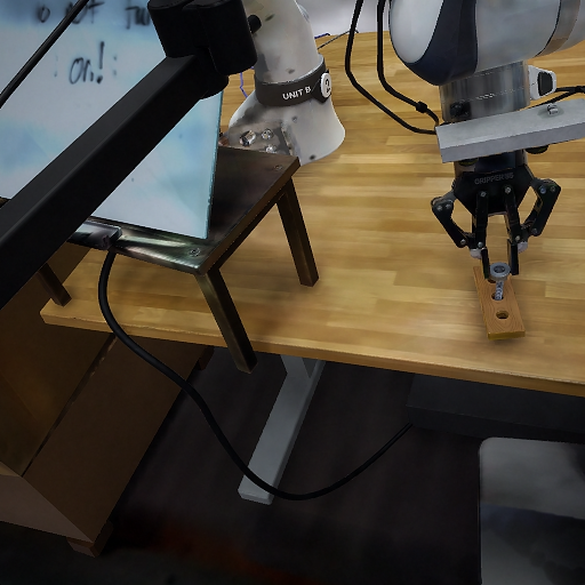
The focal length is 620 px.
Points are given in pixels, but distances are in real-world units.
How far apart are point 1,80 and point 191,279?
0.359 metres

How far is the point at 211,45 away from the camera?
373 millimetres

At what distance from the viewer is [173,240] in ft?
2.177

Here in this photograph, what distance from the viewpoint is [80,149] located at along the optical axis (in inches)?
12.83

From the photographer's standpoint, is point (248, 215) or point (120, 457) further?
point (120, 457)

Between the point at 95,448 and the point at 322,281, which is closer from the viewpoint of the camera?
the point at 322,281

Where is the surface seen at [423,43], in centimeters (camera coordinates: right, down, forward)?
(10.2, -19.4, 48.2)

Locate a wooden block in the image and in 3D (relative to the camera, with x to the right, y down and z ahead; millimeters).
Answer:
(483, 289), at (231, -3, 745)

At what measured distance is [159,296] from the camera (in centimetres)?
91.5

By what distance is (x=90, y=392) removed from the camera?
135.3 cm

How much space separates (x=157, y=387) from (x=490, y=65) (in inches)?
49.38

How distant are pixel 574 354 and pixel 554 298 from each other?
8.6 cm

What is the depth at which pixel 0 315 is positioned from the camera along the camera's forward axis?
1127 mm

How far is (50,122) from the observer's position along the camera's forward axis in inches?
29.24

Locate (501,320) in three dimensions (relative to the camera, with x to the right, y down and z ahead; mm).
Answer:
(238, 32, 706)

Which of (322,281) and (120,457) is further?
(120,457)

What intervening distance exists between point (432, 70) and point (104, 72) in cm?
38.1

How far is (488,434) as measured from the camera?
140.1 centimetres
